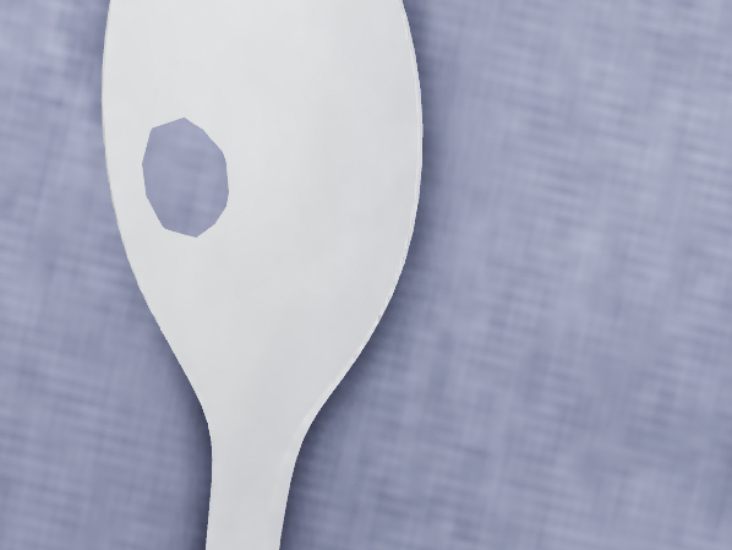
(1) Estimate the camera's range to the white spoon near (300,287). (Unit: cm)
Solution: 14 cm
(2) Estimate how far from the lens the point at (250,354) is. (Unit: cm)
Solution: 14 cm
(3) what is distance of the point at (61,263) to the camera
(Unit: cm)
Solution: 14 cm
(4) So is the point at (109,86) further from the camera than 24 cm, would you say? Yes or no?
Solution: No
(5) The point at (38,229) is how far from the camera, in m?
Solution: 0.14 m
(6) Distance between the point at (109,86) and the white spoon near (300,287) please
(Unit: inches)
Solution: 1 in
